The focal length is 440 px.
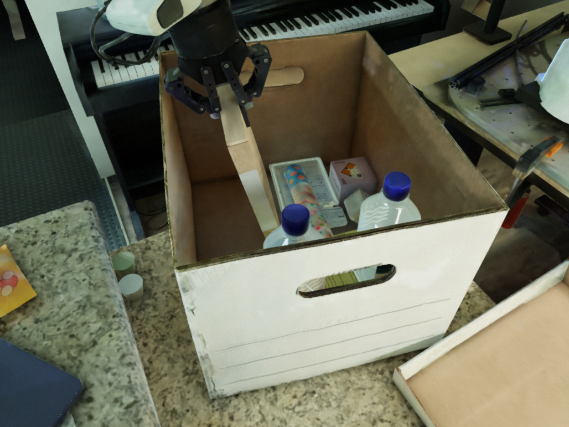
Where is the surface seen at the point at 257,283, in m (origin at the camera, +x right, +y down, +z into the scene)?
(-0.024, 0.062, 0.399)

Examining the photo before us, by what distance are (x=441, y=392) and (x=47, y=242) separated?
0.53 meters

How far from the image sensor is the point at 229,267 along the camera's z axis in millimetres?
375

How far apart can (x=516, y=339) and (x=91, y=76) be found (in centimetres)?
128.7

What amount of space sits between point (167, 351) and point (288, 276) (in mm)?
281

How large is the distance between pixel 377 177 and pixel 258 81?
27.7 centimetres

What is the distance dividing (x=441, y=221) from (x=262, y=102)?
1.344 feet

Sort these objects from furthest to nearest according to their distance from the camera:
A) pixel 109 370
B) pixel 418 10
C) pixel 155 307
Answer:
pixel 418 10, pixel 155 307, pixel 109 370

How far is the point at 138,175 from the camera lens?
194.4 centimetres

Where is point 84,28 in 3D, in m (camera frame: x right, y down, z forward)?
(-0.614, -0.568, 1.357)

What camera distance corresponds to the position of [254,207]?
2.009 ft

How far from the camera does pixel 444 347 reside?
1.861 ft

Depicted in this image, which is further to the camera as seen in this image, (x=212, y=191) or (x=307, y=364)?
(x=212, y=191)

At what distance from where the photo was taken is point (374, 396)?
0.55 meters

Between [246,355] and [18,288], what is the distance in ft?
0.89

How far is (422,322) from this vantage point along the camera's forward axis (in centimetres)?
53.4

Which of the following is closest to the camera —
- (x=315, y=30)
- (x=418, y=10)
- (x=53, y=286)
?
(x=53, y=286)

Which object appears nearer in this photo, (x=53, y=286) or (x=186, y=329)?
(x=53, y=286)

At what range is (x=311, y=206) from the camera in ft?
2.20

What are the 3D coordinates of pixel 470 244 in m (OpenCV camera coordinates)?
(0.186, 0.031, 0.439)

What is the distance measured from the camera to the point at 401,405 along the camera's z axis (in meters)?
0.54

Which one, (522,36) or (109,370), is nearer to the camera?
(109,370)

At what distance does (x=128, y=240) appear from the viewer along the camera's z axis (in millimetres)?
1815
